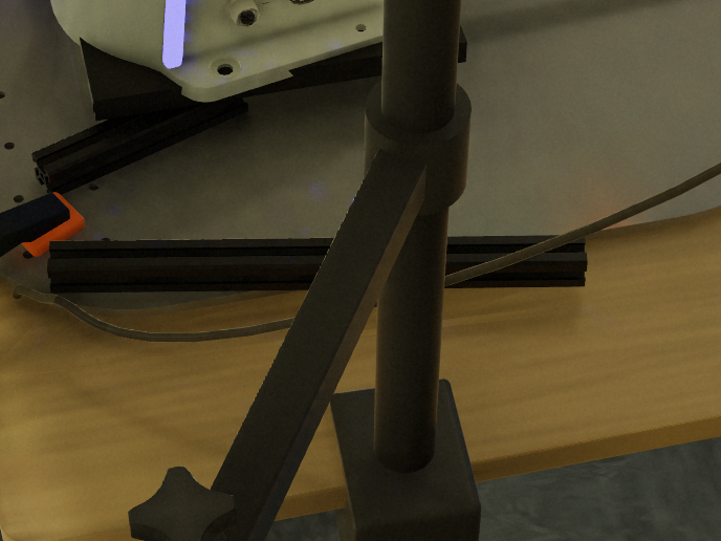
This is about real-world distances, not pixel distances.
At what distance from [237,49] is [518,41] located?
0.550 feet

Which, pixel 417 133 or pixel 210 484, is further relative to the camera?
pixel 210 484

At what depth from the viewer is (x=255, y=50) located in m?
1.137

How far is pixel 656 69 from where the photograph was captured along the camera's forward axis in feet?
3.894

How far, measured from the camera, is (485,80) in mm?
1181

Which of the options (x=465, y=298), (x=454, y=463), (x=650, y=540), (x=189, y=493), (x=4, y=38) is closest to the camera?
(x=189, y=493)

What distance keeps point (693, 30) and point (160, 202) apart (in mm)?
322

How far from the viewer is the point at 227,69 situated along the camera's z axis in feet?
3.720

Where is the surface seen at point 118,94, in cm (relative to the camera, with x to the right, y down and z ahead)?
(-12.7, -9.2, 112.1)

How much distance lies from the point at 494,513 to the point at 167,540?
126.3 centimetres

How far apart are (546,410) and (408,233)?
0.231 m

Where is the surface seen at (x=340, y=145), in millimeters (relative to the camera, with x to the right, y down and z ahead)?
(-11, -67, 1148)

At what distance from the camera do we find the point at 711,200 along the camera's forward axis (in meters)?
1.122

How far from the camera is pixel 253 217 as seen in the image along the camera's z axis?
111.3 centimetres

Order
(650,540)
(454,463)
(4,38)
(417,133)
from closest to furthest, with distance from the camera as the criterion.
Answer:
(417,133) → (454,463) → (4,38) → (650,540)

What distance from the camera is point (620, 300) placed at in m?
1.085

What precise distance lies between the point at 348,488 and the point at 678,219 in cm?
24.4

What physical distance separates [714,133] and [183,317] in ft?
1.006

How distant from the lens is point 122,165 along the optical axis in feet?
3.717

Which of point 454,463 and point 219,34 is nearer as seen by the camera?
point 454,463

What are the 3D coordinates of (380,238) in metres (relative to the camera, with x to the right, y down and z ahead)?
(0.008, -0.012, 0.805)

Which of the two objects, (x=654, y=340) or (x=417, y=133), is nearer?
(x=417, y=133)

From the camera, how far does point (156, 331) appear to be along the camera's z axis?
3.513ft
